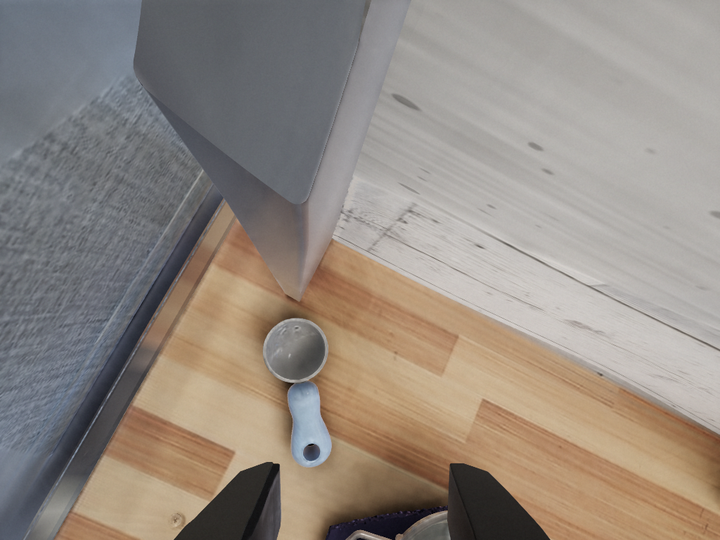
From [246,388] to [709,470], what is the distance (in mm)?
321

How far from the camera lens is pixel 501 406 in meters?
0.23

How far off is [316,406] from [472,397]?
0.10 meters

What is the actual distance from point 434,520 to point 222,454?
12.2 cm

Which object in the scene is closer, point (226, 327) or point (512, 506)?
point (512, 506)

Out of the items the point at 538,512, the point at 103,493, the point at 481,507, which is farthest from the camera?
the point at 538,512

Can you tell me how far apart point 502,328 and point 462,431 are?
0.07 metres

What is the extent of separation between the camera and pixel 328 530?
0.694 feet

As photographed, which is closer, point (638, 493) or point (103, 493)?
point (103, 493)

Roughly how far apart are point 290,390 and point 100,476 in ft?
0.37

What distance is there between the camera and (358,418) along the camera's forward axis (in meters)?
0.22

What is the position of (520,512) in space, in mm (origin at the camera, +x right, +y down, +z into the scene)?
(40, 61, 90)

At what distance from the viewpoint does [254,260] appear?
22.5 centimetres

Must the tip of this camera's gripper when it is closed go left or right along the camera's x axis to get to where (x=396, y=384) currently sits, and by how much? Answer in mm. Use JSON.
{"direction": "right", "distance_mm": 22}

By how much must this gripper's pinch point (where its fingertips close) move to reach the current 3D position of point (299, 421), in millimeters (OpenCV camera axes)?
(-35, 16, 82)

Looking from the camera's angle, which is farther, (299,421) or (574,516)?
(574,516)

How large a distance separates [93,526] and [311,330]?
0.16 meters

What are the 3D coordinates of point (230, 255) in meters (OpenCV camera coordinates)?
(-0.080, -0.009, 0.223)

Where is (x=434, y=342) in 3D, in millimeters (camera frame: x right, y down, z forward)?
(48, 47, 234)

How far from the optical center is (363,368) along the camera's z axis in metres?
0.23

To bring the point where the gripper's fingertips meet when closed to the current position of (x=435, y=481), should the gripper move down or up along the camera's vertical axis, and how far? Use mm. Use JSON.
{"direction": "down", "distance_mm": 64}

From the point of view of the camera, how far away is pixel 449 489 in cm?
11.2

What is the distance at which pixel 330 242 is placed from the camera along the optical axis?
233 mm

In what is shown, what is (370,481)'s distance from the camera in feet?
0.71

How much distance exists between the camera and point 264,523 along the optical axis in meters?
0.09

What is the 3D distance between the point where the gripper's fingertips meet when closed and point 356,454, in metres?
0.11

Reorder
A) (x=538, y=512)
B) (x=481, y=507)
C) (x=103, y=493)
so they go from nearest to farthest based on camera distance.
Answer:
(x=481, y=507)
(x=103, y=493)
(x=538, y=512)
